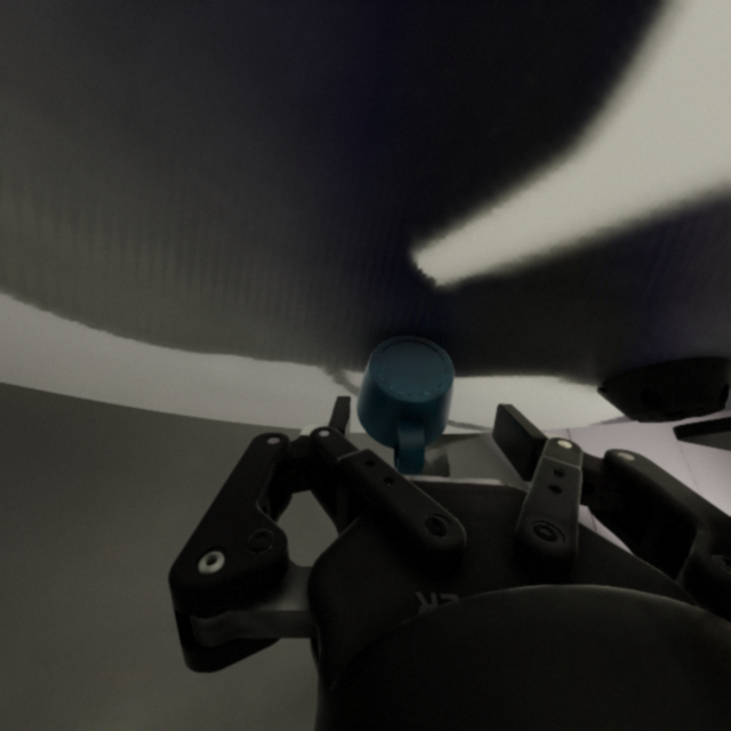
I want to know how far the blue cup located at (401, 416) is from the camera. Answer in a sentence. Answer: The range from the camera to the blue cup located at (401, 416) is 0.147 m.
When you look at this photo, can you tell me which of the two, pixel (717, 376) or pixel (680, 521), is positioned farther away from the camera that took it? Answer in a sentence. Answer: Seen from the camera, of pixel (717, 376) and pixel (680, 521) the further one is pixel (717, 376).
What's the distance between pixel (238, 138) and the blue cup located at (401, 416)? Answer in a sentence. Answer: The straight-line distance between pixel (238, 138) and the blue cup located at (401, 416) is 0.122 m.
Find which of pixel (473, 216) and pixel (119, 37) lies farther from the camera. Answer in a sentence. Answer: Of pixel (473, 216) and pixel (119, 37), the one with the larger depth is pixel (473, 216).
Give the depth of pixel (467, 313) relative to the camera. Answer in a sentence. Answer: Pixel (467, 313) has a depth from the camera of 0.148 m.
